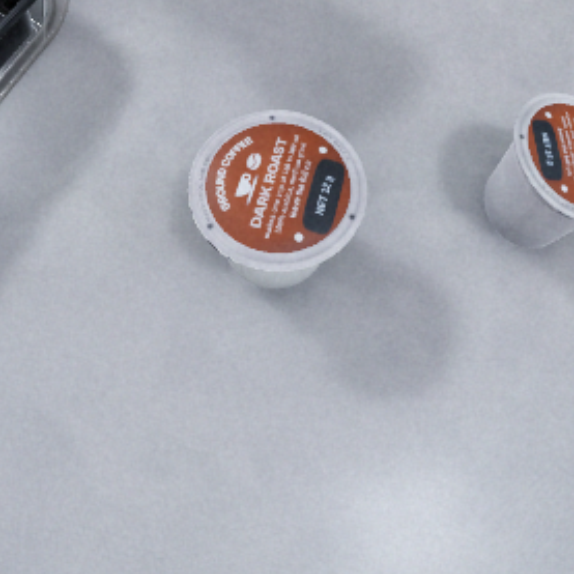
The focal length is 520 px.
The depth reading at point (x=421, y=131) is 20.0 cm.
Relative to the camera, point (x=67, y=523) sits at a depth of 15.5 cm.
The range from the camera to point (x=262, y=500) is 16.2 cm.
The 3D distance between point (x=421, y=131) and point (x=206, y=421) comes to 14.0 cm.
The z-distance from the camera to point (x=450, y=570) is 15.7 cm.
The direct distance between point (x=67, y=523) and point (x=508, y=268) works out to 18.6 cm.
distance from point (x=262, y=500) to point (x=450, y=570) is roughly 7.1 cm
